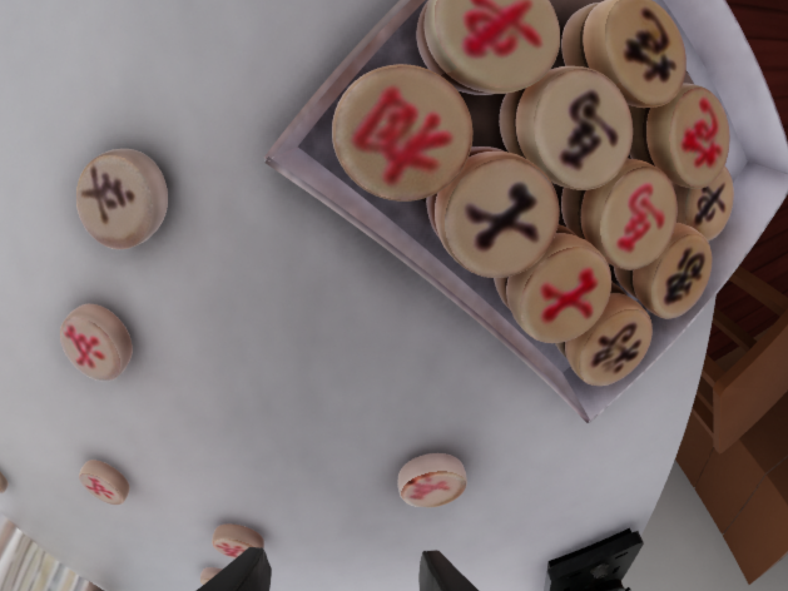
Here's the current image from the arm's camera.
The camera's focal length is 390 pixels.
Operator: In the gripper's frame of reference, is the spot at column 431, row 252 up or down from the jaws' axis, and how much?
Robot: Up by 9.1 cm.
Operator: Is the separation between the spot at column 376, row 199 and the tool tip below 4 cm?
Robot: No.
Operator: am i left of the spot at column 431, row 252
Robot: Yes.
